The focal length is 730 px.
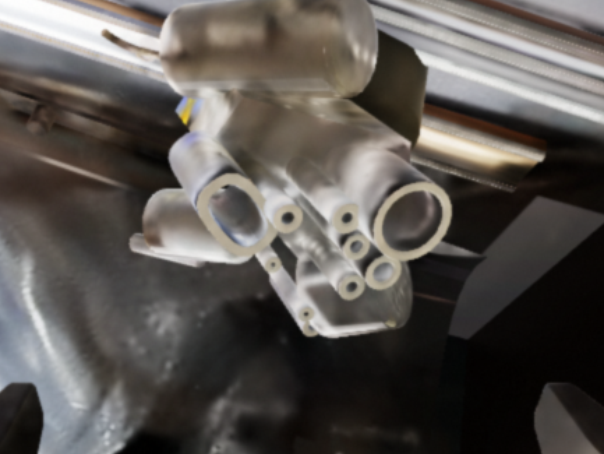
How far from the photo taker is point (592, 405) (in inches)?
4.62

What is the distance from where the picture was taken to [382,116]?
0.167 metres

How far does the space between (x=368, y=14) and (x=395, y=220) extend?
0.141 ft

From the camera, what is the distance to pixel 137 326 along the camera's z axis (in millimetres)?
244

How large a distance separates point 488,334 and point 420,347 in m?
0.046

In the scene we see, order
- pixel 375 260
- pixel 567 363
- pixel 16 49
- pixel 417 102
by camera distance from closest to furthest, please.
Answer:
pixel 375 260, pixel 417 102, pixel 16 49, pixel 567 363

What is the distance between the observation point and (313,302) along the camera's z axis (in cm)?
17.7

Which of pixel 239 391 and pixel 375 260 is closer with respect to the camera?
pixel 375 260

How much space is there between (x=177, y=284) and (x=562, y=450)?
0.523 feet

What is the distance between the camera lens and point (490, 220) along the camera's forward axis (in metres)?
0.247

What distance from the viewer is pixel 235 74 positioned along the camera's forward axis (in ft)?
0.512

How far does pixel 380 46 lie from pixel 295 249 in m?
0.052

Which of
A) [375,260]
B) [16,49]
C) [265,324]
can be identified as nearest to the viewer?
[375,260]

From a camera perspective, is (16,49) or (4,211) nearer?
(16,49)

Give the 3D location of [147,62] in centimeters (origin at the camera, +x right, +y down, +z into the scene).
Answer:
(-4.4, -4.7, 20.5)

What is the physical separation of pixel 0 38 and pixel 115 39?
0.194 ft

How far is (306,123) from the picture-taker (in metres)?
0.150

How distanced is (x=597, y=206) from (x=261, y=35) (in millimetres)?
133

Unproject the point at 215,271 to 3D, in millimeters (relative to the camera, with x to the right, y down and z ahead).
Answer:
(-31, 16, 257)

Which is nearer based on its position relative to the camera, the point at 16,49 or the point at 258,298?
the point at 16,49

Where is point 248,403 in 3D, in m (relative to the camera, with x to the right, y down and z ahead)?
(-0.018, 0.059, 0.247)

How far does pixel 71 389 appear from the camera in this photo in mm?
233

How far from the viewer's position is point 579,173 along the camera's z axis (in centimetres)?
22.1
